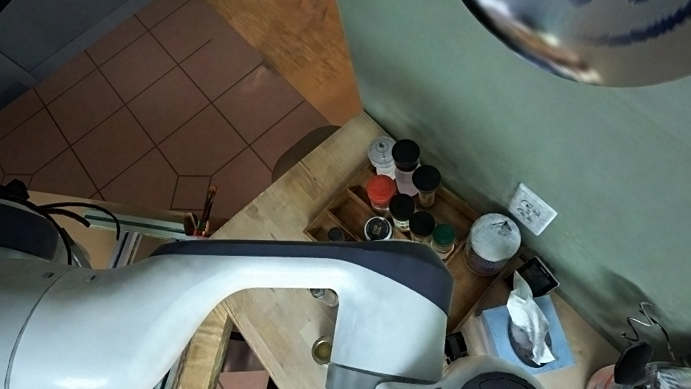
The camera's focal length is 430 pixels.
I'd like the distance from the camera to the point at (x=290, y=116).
Approximately 218.4 cm.
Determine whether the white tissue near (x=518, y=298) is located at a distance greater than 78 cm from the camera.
No.
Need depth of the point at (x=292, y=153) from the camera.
Approximately 149.9 cm.
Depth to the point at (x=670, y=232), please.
Approximately 45.1 cm.
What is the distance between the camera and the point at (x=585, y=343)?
Approximately 78.4 cm.
